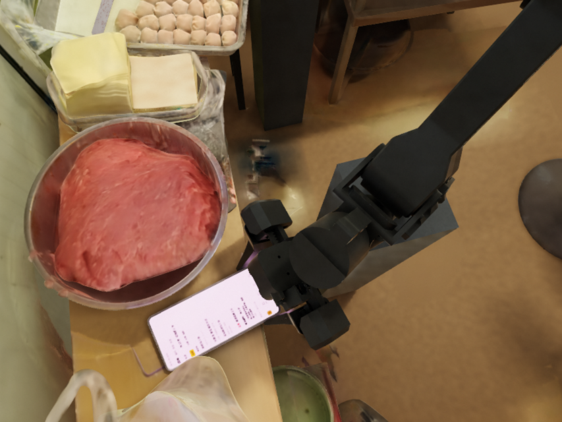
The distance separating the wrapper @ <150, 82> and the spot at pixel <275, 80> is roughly 63.8 cm.
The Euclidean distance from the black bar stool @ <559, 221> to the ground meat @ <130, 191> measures 138.6 cm.
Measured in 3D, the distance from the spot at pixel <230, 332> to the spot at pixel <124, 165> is 25.6 cm.
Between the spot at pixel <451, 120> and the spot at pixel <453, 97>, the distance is 2.0 cm.
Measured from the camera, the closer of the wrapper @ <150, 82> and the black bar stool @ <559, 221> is the wrapper.
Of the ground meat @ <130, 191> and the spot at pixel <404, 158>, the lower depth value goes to the spot at pixel <404, 158>.
